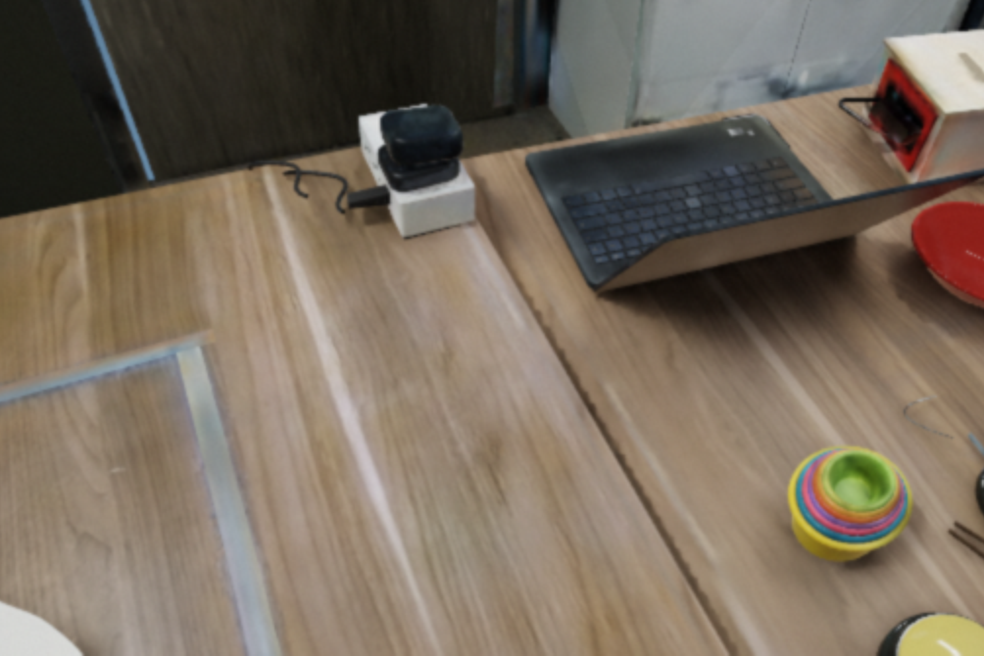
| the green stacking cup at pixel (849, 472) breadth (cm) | 5.7 |
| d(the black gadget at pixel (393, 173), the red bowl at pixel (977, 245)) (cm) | 61.4 |
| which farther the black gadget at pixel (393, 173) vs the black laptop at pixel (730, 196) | black laptop |
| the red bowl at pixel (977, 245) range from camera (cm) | 93.2 |
